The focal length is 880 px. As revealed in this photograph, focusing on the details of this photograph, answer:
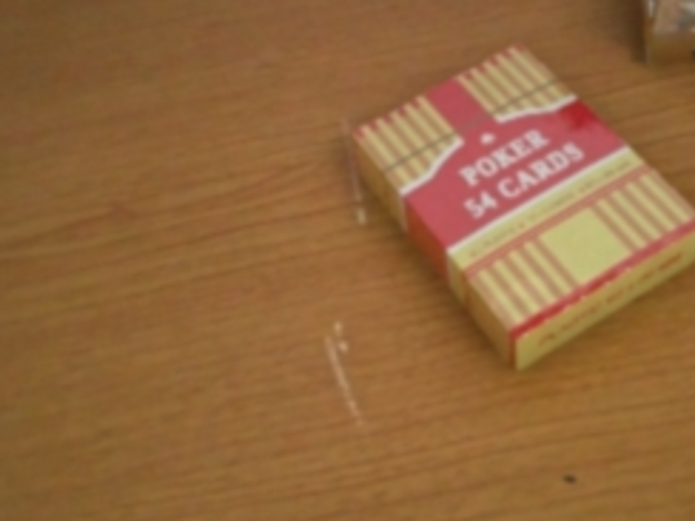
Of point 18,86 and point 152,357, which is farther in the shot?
point 18,86

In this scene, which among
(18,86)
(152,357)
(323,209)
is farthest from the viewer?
(18,86)

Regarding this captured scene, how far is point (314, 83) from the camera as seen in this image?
323mm

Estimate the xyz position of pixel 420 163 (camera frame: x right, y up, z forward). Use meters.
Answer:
(0.023, 0.030, 0.268)

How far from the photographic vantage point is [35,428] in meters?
0.263

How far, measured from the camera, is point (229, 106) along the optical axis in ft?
1.060

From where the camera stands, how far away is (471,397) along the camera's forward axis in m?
0.245

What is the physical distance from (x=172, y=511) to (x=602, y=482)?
11.6 centimetres

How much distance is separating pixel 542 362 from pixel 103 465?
0.418 ft

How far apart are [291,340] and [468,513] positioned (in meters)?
0.074

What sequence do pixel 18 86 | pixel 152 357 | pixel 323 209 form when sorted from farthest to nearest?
1. pixel 18 86
2. pixel 323 209
3. pixel 152 357

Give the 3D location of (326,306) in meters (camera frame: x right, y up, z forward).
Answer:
(-0.006, -0.014, 0.270)

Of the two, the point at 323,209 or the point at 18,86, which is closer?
the point at 323,209

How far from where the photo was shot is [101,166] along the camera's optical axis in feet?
1.039

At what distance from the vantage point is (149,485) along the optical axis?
0.811ft

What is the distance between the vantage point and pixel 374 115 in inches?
12.19

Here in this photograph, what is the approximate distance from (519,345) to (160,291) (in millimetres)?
117

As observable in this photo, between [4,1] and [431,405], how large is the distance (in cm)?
25.8

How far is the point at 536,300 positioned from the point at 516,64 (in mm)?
90

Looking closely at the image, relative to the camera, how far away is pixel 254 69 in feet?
1.088

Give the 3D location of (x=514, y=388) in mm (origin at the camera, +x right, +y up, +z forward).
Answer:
(47, -36, 244)

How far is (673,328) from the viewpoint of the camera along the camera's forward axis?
24.6 centimetres
